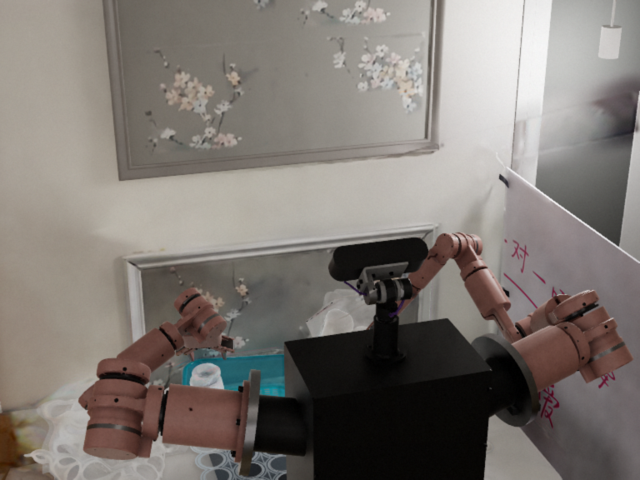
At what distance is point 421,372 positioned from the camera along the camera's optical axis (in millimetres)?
1474

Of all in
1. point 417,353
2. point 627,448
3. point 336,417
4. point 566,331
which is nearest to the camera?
point 336,417

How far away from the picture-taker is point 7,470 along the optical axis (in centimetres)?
212.3

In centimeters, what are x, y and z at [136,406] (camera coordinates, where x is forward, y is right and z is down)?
(146.8, -28.3, 25.6)

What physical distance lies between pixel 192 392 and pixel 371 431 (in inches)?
11.23

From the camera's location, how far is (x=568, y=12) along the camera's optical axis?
2.350 metres

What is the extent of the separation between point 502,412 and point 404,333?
23.8 centimetres

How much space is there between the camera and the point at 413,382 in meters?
1.450

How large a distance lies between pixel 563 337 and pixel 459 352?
22.6 cm

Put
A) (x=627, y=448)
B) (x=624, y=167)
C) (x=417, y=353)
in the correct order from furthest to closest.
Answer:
(x=624, y=167) → (x=627, y=448) → (x=417, y=353)

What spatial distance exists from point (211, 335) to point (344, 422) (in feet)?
1.643

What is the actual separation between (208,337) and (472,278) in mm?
590

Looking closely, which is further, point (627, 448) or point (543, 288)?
point (543, 288)

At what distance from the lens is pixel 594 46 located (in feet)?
7.892

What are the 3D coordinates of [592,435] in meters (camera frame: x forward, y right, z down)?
(2.259, 0.646, 0.463)

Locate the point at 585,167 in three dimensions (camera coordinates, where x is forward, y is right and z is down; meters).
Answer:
(2.538, 0.706, -0.192)

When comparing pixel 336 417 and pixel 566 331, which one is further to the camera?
pixel 566 331

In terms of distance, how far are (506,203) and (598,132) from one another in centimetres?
32.1

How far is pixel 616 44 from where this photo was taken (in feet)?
6.960

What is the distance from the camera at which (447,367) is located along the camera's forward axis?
1.490 m

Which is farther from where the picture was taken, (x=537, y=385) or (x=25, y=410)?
(x=25, y=410)

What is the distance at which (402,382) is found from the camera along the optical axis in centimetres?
144.8

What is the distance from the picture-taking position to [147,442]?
147.9cm
